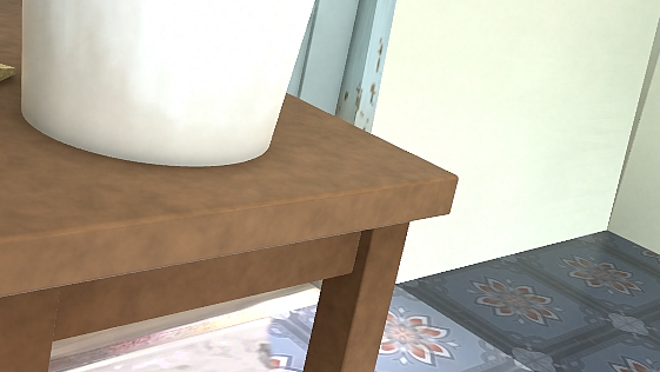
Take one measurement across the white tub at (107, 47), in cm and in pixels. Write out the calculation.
True size: about 17.1 cm
Edge pixels: (22, 16), (292, 70)
Size in the image = sqrt((292 - 22)^2 + (70 - 16)^2) = 275 px
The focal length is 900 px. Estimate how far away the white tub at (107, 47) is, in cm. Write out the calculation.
Depth = focal length * true size / size in the image = 900 * 17.1 / 275 = 56.0 cm
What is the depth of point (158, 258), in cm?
49.0
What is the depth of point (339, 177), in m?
0.609
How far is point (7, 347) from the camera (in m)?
0.465
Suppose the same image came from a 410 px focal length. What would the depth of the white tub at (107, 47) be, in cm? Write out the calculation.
Depth = focal length * true size / size in the image = 410 * 17.1 / 275 = 25.5 cm
